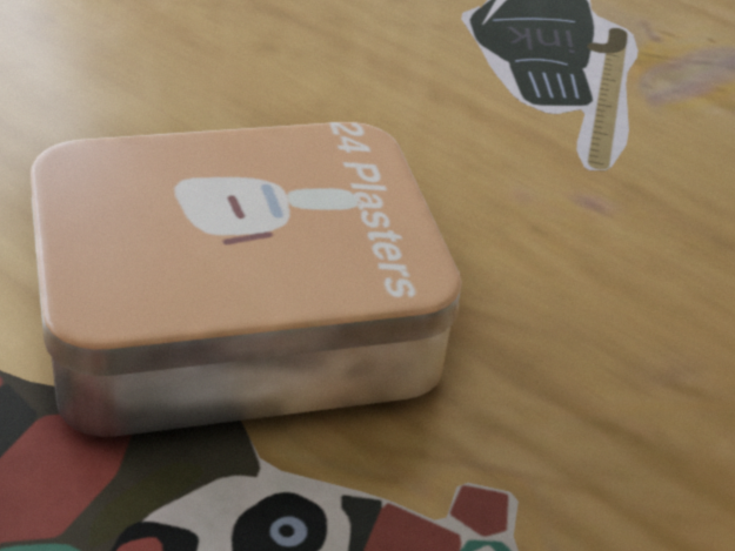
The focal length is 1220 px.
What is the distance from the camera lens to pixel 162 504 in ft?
0.655

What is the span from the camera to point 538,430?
22.0cm

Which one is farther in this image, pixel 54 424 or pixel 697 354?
pixel 697 354

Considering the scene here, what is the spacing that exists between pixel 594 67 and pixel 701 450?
0.440 feet

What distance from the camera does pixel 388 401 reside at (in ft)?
0.722

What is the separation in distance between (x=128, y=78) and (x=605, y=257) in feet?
0.405

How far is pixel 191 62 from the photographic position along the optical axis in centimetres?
30.6

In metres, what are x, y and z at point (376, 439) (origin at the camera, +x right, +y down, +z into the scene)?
(0.002, 0.029, 0.215)

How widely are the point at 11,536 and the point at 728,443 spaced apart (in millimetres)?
126

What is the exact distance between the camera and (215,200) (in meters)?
0.225

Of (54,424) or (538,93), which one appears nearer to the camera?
(54,424)

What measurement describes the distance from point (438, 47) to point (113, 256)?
0.141m

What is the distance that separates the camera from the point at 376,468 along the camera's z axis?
21.0cm

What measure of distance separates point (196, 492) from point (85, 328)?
33 mm

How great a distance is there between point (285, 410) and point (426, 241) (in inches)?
1.56

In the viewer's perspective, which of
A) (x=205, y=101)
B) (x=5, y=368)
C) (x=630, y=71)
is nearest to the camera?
(x=5, y=368)

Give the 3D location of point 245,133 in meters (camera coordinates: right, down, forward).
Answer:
(-0.024, -0.028, 0.242)

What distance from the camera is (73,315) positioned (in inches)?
7.80

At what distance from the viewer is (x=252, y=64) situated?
30.8cm

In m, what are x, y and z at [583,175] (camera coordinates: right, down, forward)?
(0.050, -0.023, 0.283)

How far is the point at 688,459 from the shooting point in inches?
8.57

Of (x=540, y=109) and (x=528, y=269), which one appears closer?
(x=528, y=269)

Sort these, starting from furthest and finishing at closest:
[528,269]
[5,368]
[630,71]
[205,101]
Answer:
[630,71]
[205,101]
[528,269]
[5,368]
